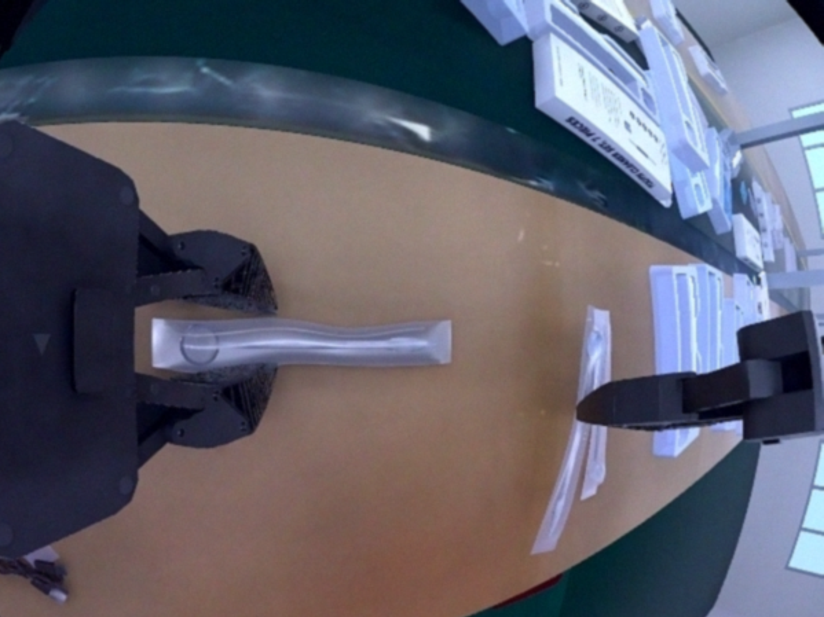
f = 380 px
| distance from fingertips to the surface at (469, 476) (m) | 0.174 |
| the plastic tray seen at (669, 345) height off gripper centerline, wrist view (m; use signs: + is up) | -0.011 |
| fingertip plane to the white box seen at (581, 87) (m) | 0.136 |
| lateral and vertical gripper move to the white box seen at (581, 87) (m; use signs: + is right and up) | (+0.244, +0.255) |
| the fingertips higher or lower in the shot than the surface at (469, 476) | higher |
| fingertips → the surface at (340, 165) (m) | 0.117 |
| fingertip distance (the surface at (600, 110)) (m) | 0.389 |
